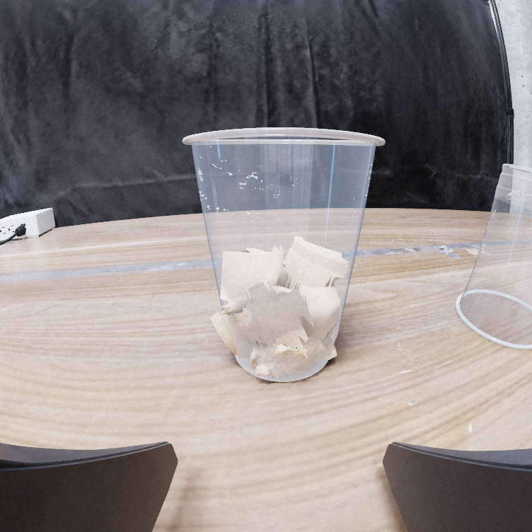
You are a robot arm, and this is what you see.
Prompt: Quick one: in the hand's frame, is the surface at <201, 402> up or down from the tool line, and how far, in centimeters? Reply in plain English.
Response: The TCP, moving up or down in the gripper's own frame to center on the surface at <201, 402>, needs to go 1.7 cm down.

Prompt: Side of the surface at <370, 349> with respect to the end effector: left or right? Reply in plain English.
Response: To reach the surface at <370, 349>, the hand has to go right.

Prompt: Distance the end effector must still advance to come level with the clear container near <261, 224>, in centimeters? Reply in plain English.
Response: The remaining forward travel before the fingers are even with the clear container near <261, 224> is 4.2 cm.

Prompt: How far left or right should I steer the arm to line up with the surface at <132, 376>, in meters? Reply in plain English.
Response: The left/right displacement of the surface at <132, 376> relative to the tool tip is 0.087 m to the left.

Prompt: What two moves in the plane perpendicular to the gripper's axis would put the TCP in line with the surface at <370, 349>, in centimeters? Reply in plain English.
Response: To center the surface at <370, 349> on the tool axis, the gripper moves 5.7 cm to the right and 1.2 cm down.

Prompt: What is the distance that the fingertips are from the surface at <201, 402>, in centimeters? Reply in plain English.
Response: Distance from the claw tips to the surface at <201, 402> is estimated at 6.4 cm.

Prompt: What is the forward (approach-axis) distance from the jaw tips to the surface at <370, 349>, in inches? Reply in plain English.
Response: Moving straight along its axis, the tool tip reaches the level of the surface at <370, 349> after 3.5 in.

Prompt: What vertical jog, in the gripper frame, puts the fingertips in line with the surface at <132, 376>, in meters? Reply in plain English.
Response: In the gripper's frame, the vertical correction needed to align with the surface at <132, 376> is 0.015 m down.

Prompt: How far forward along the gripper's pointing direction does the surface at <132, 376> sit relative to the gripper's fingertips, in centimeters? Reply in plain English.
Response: The forward distance from the fingertips along the gripper's pointing direction to the surface at <132, 376> is 5.9 cm.

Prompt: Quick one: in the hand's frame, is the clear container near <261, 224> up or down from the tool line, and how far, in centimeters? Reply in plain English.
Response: In the gripper's own frame, the vertical correction needed to align with the clear container near <261, 224> is 7.3 cm up.

